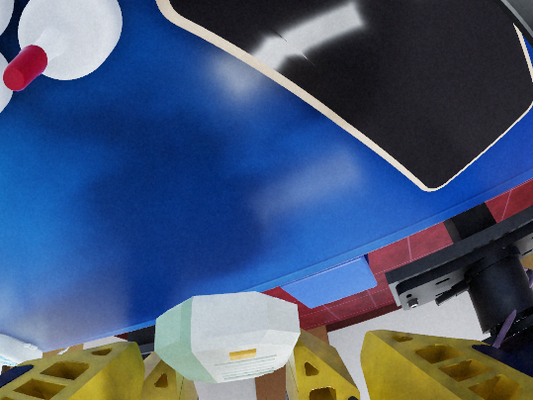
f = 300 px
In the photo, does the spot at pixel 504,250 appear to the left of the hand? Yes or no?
No.
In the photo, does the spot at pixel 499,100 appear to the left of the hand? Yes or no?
No.
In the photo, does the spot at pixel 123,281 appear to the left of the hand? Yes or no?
Yes.
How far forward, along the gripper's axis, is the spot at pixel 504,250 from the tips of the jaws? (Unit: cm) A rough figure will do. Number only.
10
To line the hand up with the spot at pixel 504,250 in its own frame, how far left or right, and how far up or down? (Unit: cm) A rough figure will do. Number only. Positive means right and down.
(23, 2)
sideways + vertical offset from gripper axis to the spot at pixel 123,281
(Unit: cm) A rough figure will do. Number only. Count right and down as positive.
(-9, 4)
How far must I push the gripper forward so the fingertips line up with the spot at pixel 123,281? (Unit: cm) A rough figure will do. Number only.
11
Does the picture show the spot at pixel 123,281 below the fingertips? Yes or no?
No.
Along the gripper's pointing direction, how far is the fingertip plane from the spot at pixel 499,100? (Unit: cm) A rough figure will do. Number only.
3
